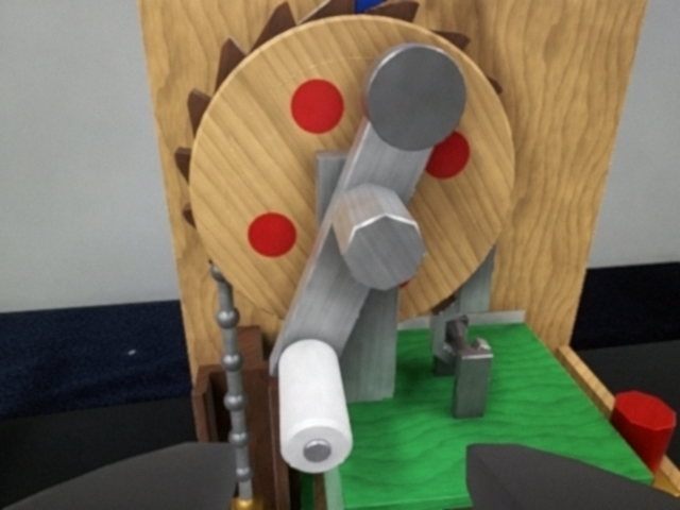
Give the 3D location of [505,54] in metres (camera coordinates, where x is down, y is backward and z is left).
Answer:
(-0.071, -0.182, -0.058)

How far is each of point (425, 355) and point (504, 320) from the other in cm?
5.1

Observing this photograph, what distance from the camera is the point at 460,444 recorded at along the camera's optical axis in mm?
158

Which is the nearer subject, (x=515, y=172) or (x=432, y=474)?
(x=432, y=474)

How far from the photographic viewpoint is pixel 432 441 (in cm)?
16.0

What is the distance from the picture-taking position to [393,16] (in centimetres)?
13.1

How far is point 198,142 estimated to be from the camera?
0.125 meters

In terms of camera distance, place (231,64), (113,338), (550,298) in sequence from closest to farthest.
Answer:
(231,64)
(550,298)
(113,338)

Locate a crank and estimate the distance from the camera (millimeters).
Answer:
(400, 145), 114 millimeters

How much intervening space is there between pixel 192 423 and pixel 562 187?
30.5 cm

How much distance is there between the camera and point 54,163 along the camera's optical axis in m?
0.552

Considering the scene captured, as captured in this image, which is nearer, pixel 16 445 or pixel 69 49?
pixel 16 445

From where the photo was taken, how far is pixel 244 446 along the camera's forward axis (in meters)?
0.176

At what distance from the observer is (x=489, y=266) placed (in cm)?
15.5

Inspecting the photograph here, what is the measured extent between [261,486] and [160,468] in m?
0.152

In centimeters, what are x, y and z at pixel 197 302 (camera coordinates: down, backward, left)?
(1.9, -20.9, 5.8)

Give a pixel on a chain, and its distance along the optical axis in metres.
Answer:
(230,323), 0.154 metres

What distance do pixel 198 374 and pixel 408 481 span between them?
0.085 metres

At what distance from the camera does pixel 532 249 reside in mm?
217
